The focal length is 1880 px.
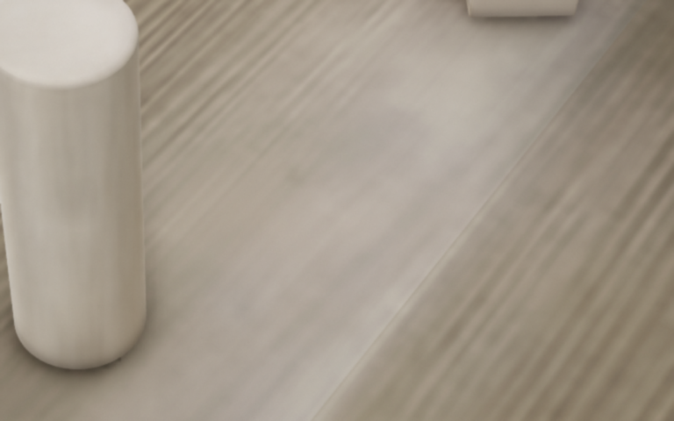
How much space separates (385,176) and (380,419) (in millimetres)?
71

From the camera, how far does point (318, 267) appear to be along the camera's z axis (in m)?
0.437

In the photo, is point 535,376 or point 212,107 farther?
point 212,107

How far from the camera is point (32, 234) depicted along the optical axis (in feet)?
1.249

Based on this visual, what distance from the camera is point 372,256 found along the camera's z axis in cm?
44.0

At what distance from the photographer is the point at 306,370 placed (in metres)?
0.418

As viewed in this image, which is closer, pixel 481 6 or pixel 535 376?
pixel 535 376

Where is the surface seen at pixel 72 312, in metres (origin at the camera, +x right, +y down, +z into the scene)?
(-0.056, 0.022, 0.398)

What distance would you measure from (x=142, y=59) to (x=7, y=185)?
109 mm

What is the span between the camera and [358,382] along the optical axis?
416 mm

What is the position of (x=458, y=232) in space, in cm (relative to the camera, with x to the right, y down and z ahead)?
(2.9, 0.5, 44.6)

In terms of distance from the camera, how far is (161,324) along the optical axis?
0.423 metres

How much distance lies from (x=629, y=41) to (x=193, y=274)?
0.138 meters

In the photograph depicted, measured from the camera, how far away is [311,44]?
0.485m

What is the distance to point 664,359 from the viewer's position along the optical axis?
1.396 ft

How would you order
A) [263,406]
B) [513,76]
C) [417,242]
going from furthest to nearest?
[513,76] > [417,242] > [263,406]

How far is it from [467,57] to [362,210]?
0.060 metres

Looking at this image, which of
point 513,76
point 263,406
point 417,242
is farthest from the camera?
point 513,76

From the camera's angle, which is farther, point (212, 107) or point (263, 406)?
point (212, 107)

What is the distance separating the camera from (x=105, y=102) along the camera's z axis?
354 mm

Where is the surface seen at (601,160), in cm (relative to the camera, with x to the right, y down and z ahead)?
(6.5, -1.2, 46.4)

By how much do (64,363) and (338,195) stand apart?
81 millimetres

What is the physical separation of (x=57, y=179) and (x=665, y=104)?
7.06 inches
